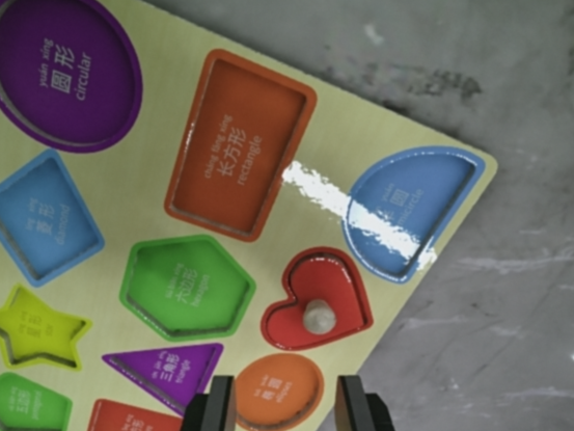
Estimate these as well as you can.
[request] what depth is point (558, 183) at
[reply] 141 millimetres
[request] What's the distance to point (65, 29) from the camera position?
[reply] 112 millimetres
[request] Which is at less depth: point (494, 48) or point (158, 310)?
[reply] Point (494, 48)
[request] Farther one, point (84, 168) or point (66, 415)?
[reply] Point (66, 415)
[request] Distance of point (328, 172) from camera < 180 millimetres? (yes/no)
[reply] Yes
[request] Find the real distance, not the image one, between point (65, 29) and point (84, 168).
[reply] 43 millimetres
